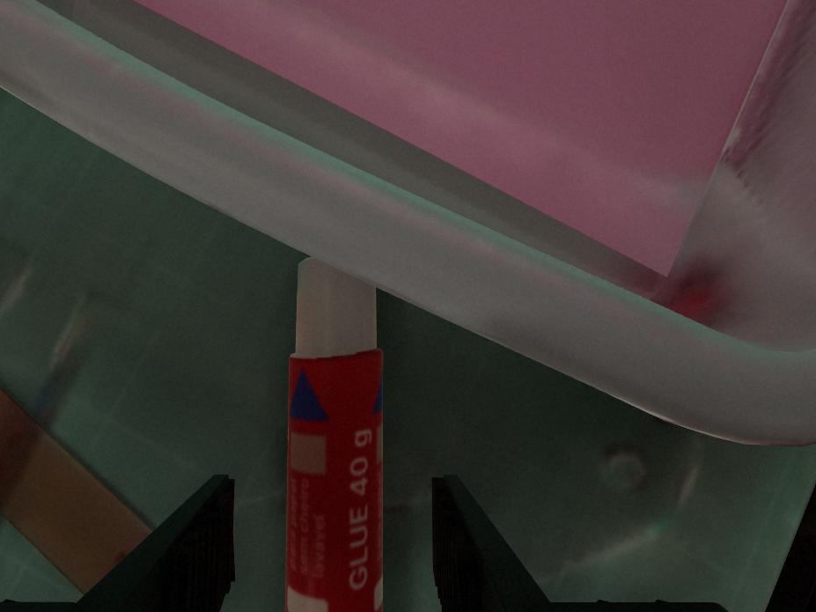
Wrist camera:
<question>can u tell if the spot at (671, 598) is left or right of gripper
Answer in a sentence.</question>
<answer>Aligning the TCP with the spot at (671, 598) requires a shift to the right.</answer>
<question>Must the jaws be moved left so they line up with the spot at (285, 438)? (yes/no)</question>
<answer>Yes</answer>
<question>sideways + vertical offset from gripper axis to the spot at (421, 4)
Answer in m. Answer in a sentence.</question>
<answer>The alignment correction needed for the spot at (421, 4) in the gripper's own frame is 0.027 m to the right and 0.156 m up.</answer>
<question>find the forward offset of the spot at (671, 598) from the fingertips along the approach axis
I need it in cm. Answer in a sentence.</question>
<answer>Depth-wise, along the approach, the spot at (671, 598) lies in front of the fingers by 2.7 cm.</answer>
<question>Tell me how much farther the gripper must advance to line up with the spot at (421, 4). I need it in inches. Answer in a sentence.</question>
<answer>To be level with the spot at (421, 4), the gripper must still advance 0.5 in.</answer>
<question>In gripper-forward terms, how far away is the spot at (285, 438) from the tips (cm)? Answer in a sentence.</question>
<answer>The forward offset of the spot at (285, 438) from the gripper's fingertips along the approach axis is 2.7 cm.</answer>
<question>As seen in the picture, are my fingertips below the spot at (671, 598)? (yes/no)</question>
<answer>No.</answer>
